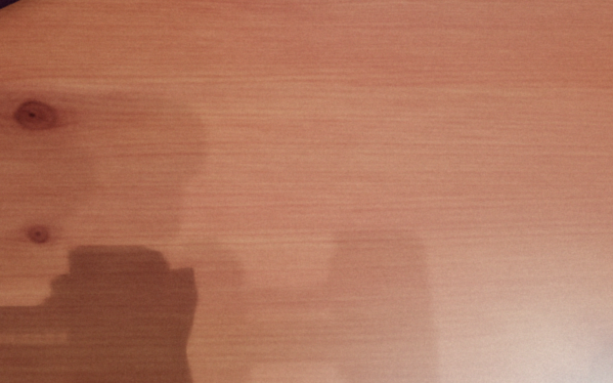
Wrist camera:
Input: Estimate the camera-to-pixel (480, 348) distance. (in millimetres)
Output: 276 millimeters.
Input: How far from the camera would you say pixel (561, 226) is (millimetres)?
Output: 285 millimeters.
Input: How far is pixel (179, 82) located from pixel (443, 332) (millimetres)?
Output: 151 millimeters.
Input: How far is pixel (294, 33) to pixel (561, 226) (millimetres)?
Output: 140 millimeters.
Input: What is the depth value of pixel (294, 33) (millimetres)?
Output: 306 millimeters.
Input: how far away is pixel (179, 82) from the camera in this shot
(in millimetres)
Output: 303 millimeters.
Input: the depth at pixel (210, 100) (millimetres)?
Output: 301 millimeters.
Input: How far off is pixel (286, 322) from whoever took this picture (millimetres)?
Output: 280 millimeters.
